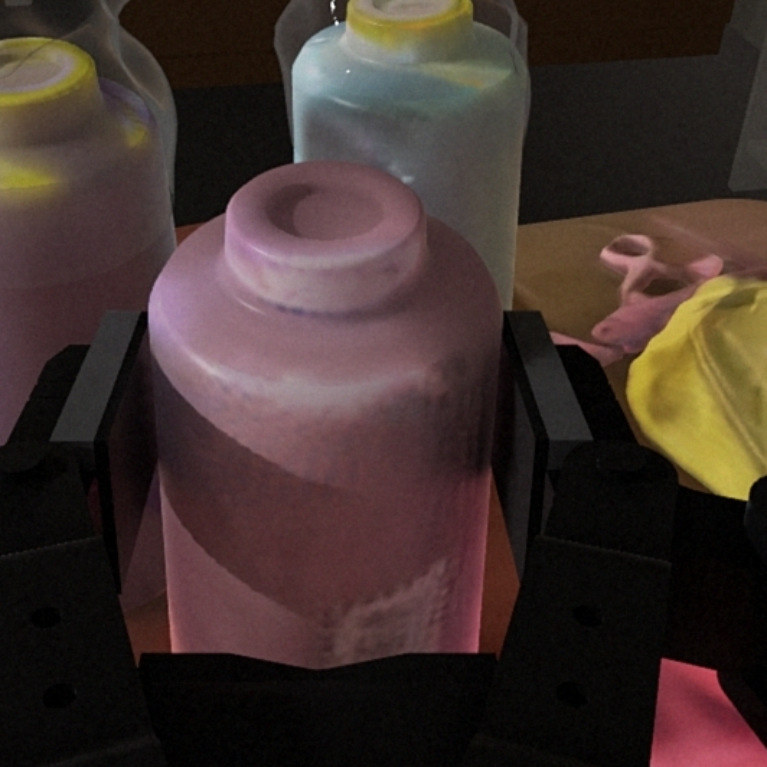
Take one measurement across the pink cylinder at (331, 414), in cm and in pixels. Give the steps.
Real size ≈ 4.5 cm
Edges: (156, 414), (494, 414)
Size in the image = 494 − 156 = 338 px
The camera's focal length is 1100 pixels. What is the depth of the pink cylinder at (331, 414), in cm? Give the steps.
Depth = focal length × real size / size in the image = 1100 × 4.5 / 338 = 14.6 cm
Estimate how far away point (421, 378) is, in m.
0.134
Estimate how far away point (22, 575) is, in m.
0.095
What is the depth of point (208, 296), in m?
0.143
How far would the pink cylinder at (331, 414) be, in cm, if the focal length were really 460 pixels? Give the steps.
Depth = focal length × real size / size in the image = 460 × 4.5 / 338 = 6.1 cm
